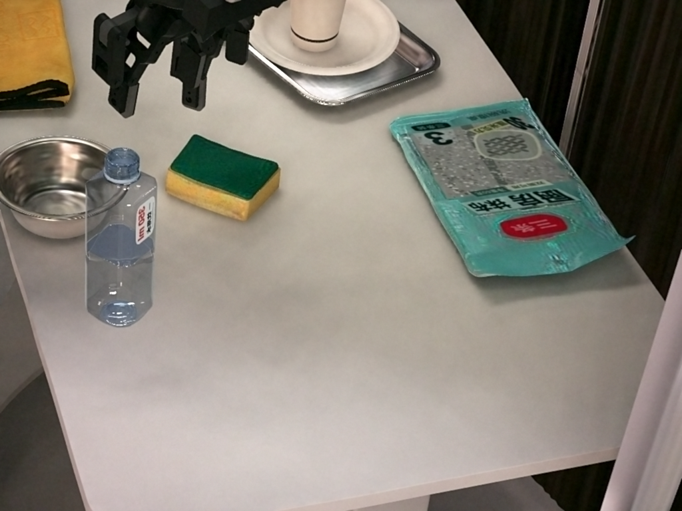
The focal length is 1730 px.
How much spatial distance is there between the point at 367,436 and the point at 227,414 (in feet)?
0.409

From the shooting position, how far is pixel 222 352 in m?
1.582

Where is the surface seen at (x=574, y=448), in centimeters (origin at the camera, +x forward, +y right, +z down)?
(153.2, 20.6, 17.1)

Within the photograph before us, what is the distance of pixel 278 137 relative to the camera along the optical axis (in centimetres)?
184.4

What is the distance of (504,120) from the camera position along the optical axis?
73.59 inches

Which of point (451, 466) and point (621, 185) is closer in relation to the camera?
point (451, 466)

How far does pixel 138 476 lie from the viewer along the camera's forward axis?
1.456m

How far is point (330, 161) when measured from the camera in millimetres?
1821

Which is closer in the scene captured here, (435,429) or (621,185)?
(435,429)

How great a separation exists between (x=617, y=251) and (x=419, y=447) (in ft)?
1.188

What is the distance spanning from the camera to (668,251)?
205.2 cm

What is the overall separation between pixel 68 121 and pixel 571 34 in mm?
656

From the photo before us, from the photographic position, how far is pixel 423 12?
206.6cm

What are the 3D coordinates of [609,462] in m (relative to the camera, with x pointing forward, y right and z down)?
(2.281, 0.353, 0.272)

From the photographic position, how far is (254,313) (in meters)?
1.627

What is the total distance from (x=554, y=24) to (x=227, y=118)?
495mm

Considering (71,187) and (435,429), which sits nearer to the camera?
(435,429)

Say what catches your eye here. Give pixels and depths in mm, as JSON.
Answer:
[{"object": "plastic bottle", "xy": [119, 207], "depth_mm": 1489}]
